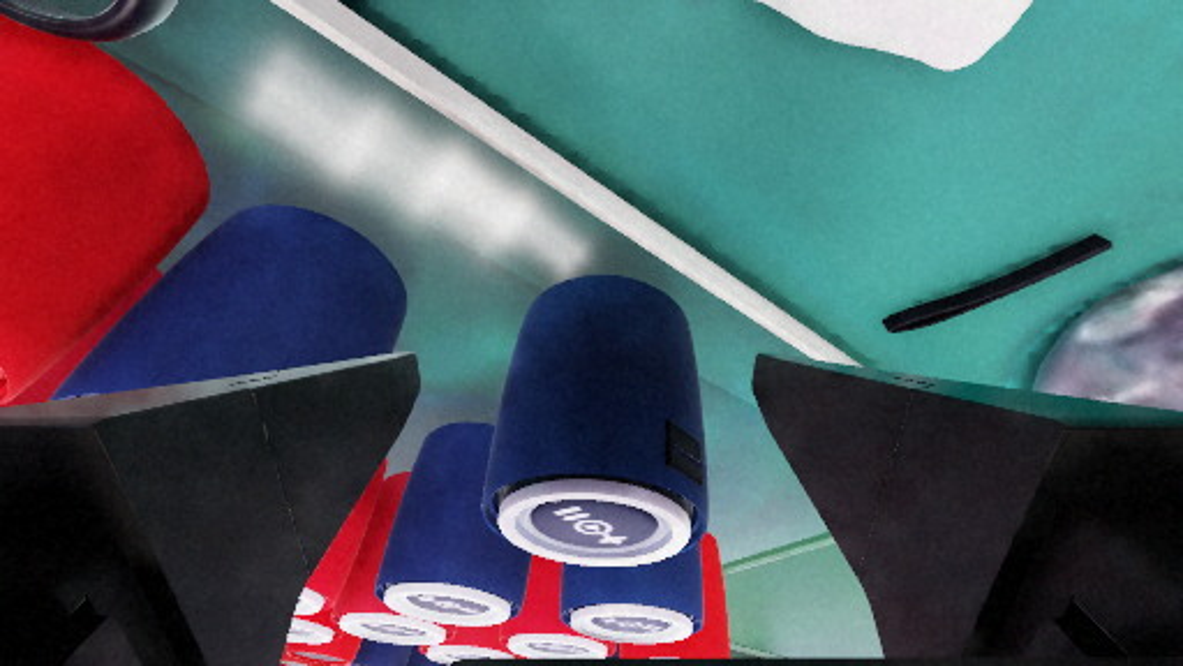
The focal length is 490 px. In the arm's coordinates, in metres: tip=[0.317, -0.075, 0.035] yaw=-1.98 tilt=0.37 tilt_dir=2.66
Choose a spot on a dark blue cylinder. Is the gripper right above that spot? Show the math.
Dark blue cylinder: at (618, 445)
Spot straight below the gripper: (593, 204)
Error right in the picture ≈ 0.010 m
Error up in the picture ≈ -0.043 m
Picture right, in the arm's axes = (cos(yaw), sin(yaw)) = (cos(-1.98), sin(-1.98)) = (-0.398, -0.917)
Picture up, in the arm's axes = (-sin(yaw), cos(yaw)) = (0.917, -0.398)
Move = error right × picture right + error up × picture up = 0.010 × (-0.398, -0.917) + (-0.043) × (0.917, -0.398) = (-0.043, 0.008) m
Goal = tip + move = (0.317, -0.075) + (-0.043, 0.008) = (0.274, -0.067) m
Length of the move = √((-0.043)² + 0.008²) = 0.044 m
Lined up (within 0.02 m)? 0.044 ≥ 0.02, so no
